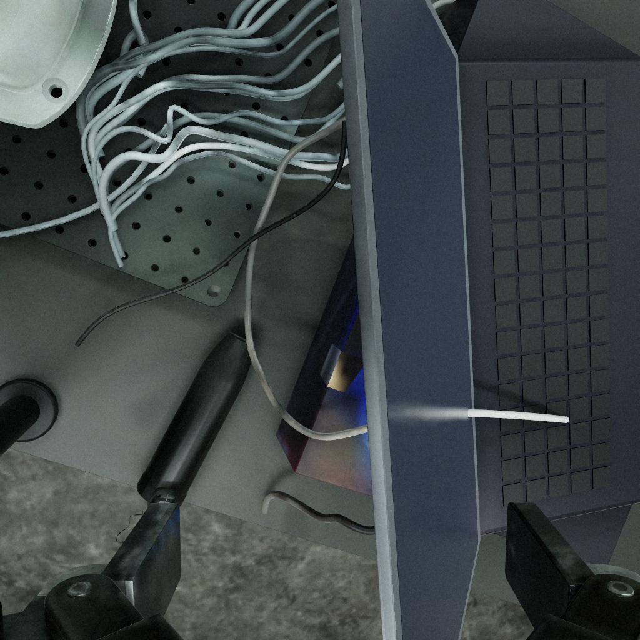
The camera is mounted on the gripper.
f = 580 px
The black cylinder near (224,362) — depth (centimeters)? 46.6 cm
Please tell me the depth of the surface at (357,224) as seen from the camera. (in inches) 6.9 in
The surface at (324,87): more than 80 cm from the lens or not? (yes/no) no
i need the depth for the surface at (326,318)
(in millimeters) 499 mm
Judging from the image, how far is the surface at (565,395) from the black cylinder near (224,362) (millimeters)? 263 mm
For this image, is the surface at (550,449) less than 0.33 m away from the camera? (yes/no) no
